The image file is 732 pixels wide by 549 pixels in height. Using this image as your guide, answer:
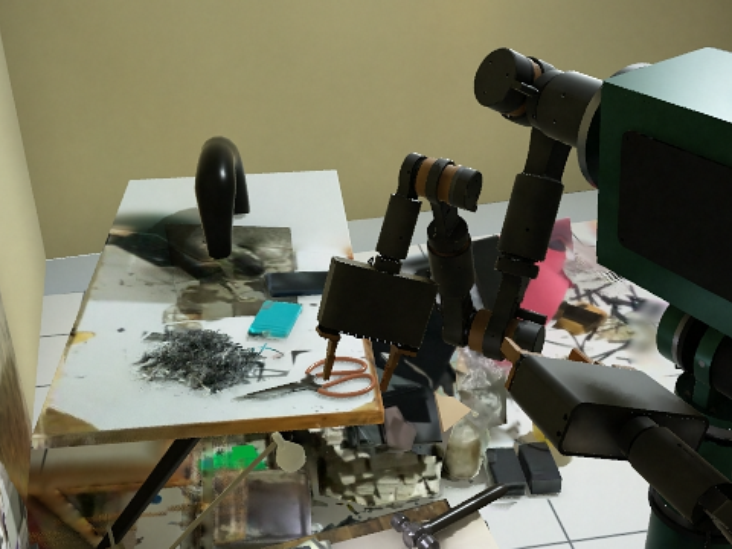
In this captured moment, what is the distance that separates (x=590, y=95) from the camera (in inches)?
44.24

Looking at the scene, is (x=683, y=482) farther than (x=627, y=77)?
No

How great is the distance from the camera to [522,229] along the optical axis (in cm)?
128.7

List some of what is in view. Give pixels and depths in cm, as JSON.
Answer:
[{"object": "teal card holder", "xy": [272, 317], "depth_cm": 151.4}, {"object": "orange handled scissors", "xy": [308, 380], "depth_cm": 135.6}, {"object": "grey ball peen hammer", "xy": [410, 531], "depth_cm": 118.7}]

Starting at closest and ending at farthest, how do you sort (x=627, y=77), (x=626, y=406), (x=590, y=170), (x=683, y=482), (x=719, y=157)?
(x=683, y=482) → (x=626, y=406) → (x=719, y=157) → (x=627, y=77) → (x=590, y=170)

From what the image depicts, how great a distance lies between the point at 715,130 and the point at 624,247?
21.8 centimetres

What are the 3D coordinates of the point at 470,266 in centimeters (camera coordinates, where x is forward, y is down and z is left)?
(122.3, -1.2, -14.4)

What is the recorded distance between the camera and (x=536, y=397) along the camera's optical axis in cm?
73.6

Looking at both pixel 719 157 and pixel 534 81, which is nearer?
pixel 719 157

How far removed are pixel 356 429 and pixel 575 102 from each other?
3.881 feet

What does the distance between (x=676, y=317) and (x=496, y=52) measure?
44.0 centimetres

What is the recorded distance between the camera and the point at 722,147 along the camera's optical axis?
34.97 inches

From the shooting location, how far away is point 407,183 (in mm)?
1121

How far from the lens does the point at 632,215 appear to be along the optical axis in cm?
103.4

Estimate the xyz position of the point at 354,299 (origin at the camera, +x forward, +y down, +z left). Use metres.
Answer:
(1.132, 0.032, 0.015)

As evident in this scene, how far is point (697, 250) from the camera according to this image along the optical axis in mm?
960

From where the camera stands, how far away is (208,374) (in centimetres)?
136.1

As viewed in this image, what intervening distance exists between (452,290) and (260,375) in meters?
0.34
